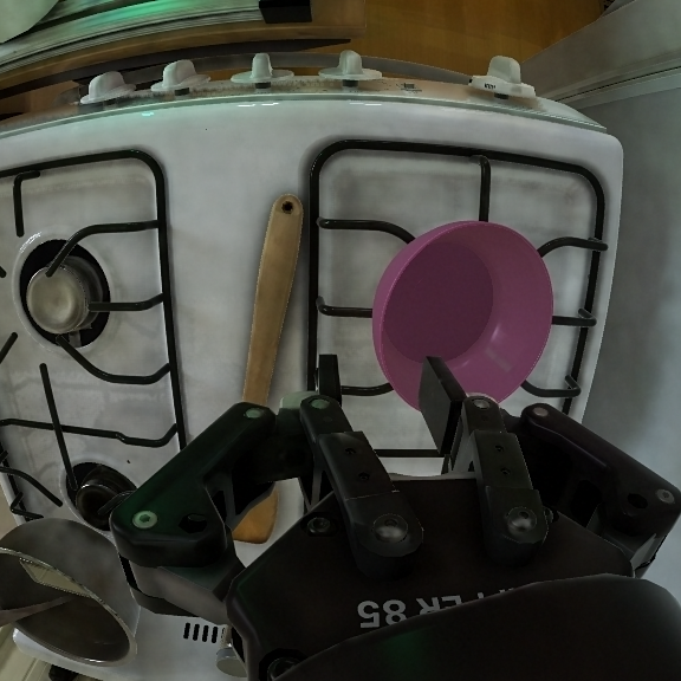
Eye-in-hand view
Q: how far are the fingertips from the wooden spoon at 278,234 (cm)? About 15.2 cm straight-line.
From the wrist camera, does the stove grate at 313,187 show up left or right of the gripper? Pretty sure it's left.
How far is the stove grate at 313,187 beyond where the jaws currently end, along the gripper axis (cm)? Close to 15.3 cm.
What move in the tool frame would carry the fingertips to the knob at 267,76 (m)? Move 0.059 m left, 0.158 m up and 0.195 m forward.
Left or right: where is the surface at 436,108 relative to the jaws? Right!
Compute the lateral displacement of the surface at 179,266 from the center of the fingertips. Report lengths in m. 0.123 m left, roughly.
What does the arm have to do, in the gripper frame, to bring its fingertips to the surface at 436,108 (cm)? Measured from the fingertips in the gripper's frame, the surface at 436,108 lies 6.2 cm right, 13.0 cm up and 15.5 cm forward.
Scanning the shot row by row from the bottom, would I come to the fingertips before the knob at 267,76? Yes.
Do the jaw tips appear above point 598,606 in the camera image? Yes.
